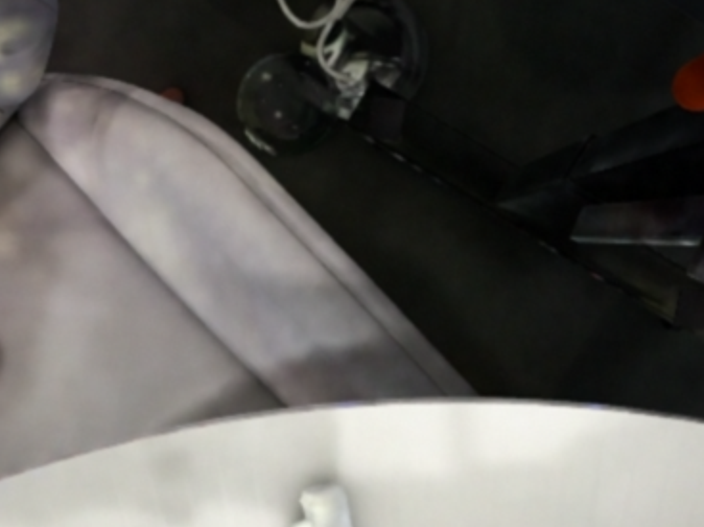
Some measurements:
- For the spot at pixel (169, 424) and the spot at pixel (497, 66), which is farther from the camera?
- the spot at pixel (497, 66)
- Say the depth of the spot at pixel (307, 207).
- approximately 95.7 centimetres
- What distance separates the spot at pixel (570, 522) from the camera?
- approximately 22.4 centimetres
- How far away does the spot at pixel (71, 238) sit from the point where this was shot?
- approximately 49.0 centimetres
- Compare the spot at pixel (66, 98) with the spot at pixel (409, 194): which one is closer to the camera?
- the spot at pixel (66, 98)
- Estimate how far the spot at pixel (71, 238) lies from the spot at pixel (570, 522) in the physical scene.
- approximately 40.0 centimetres
